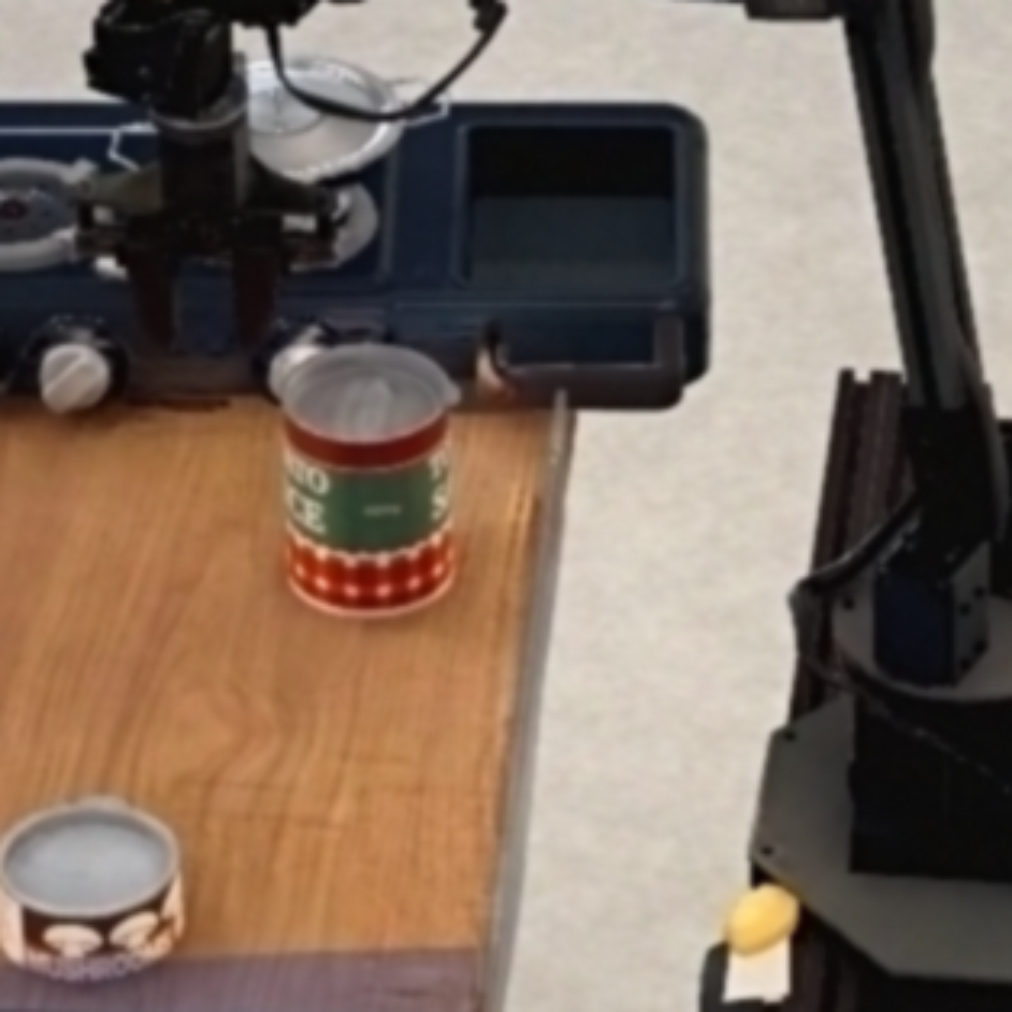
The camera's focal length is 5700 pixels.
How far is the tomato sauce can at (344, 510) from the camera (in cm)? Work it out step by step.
True size ≈ 6.3 cm
Edges: (286, 512), (450, 508)
Size in pixels = sqrt((450 - 286)^2 + (512 - 508)^2) = 164 px
Depth = focal length * true size / size in pixels = 5700 * 6.3 / 164 = 219.0 cm
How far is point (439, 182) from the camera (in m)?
2.390
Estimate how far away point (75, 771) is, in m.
2.126
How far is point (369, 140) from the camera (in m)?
2.322
